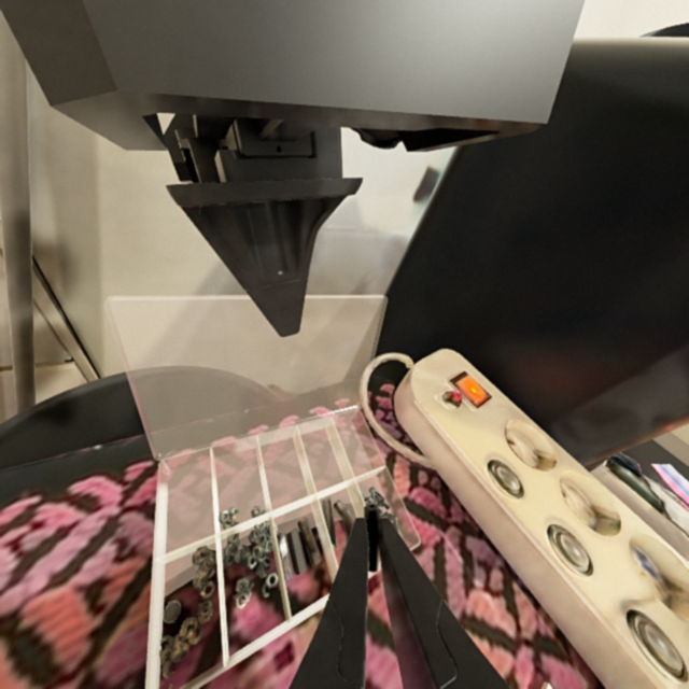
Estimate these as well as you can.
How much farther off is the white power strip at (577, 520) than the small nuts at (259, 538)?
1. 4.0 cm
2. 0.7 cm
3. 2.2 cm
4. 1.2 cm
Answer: 3. 2.2 cm
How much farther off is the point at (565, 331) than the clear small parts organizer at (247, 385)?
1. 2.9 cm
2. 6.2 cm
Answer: 2. 6.2 cm
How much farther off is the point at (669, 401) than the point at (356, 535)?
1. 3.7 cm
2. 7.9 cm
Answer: 2. 7.9 cm
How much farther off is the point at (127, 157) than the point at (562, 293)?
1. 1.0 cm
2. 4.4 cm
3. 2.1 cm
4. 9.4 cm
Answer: 4. 9.4 cm
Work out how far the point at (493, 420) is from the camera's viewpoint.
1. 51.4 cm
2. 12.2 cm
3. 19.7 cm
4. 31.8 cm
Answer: 3. 19.7 cm
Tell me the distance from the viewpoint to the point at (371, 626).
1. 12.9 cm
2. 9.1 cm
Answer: 1. 12.9 cm
